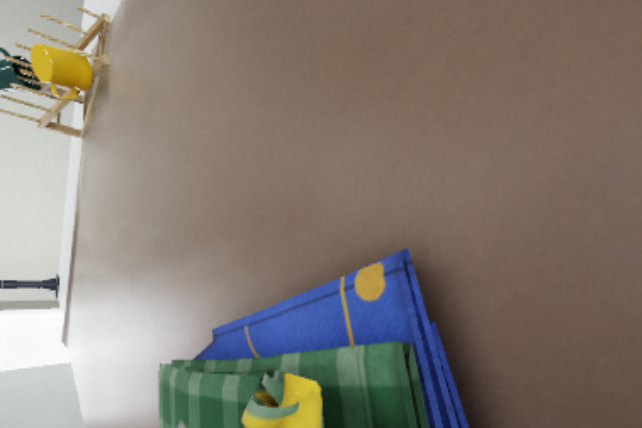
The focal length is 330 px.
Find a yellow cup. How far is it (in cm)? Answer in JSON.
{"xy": [78, 73], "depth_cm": 65.0}
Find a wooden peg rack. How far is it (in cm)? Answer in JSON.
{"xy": [104, 19], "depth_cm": 67.1}
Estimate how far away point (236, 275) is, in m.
0.239
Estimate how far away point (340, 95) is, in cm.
17.0
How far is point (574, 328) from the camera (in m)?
0.094
